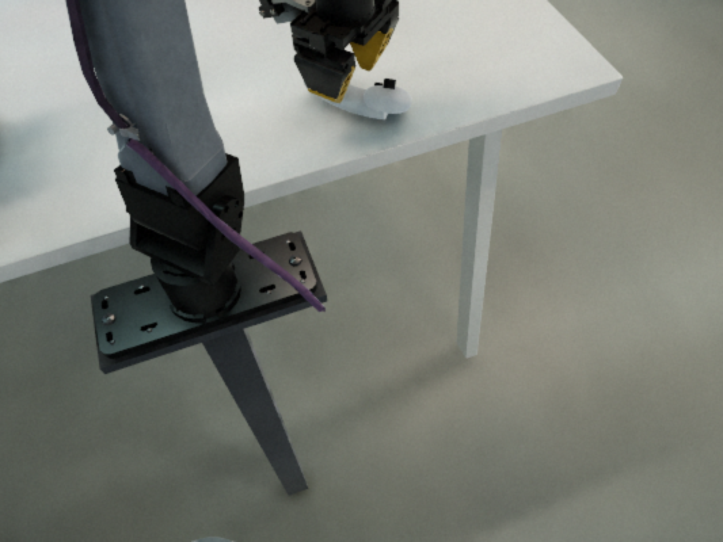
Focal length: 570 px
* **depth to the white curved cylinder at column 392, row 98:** 621 mm
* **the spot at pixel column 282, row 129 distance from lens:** 659 mm
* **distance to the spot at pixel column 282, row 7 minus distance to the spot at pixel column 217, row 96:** -98 mm
